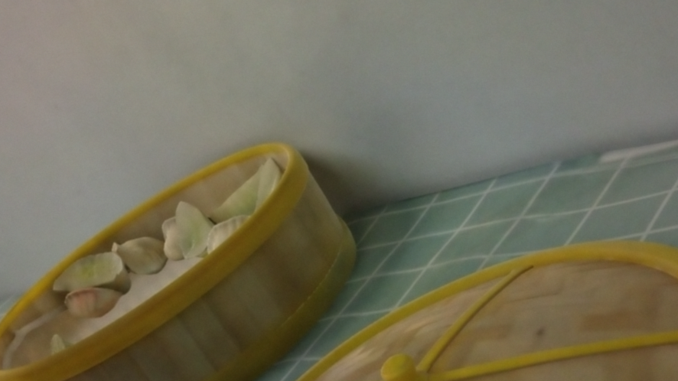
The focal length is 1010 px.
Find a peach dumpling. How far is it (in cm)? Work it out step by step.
Position in the image: (83, 302)
Edge pixels: (65, 302), (117, 302)
Apparent span = 117 − 65 = 52 px
Physical span ≈ 4.1 cm
Depth = focal length × physical span / apparent span = 1010 × 4.1 / 52 = 79.6 cm
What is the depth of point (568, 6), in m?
0.55
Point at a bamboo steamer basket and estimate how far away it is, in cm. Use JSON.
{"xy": [197, 324], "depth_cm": 57.4}
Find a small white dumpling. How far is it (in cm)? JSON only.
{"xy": [140, 257], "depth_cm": 77.4}
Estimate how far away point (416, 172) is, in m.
0.69
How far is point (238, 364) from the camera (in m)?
0.59
